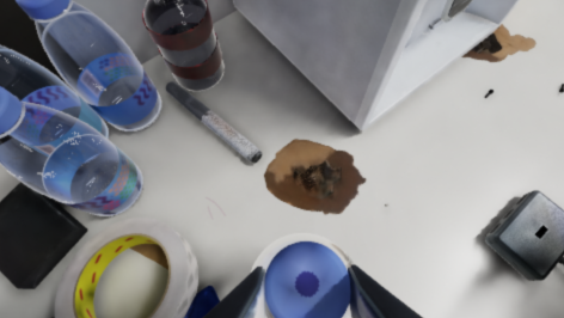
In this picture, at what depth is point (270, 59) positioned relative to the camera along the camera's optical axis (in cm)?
39.4

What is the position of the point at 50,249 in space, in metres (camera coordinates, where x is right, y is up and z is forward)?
(-0.211, -0.082, 0.288)

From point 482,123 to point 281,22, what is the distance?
249 mm

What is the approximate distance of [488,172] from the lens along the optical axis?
32.7cm

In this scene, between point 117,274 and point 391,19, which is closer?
point 391,19

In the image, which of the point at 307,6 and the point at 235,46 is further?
the point at 235,46

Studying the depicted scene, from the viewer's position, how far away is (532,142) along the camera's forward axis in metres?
0.339

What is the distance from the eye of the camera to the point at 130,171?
297 millimetres

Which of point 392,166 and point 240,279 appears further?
point 392,166

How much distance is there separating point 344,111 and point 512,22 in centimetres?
27.7

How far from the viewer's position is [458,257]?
0.965 feet

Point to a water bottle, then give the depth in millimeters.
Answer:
[37,148], 208 millimeters

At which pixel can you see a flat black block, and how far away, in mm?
[18,222], 298 mm

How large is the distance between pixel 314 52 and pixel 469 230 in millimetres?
230

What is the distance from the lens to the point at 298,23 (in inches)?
12.01

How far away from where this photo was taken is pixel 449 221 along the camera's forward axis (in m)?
0.308

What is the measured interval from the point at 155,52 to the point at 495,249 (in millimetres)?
432

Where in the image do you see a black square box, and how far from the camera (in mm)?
(541, 225), 284 mm

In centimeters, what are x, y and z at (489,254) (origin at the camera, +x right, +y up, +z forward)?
(19.6, -9.0, 29.5)

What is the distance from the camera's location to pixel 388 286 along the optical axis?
0.938ft
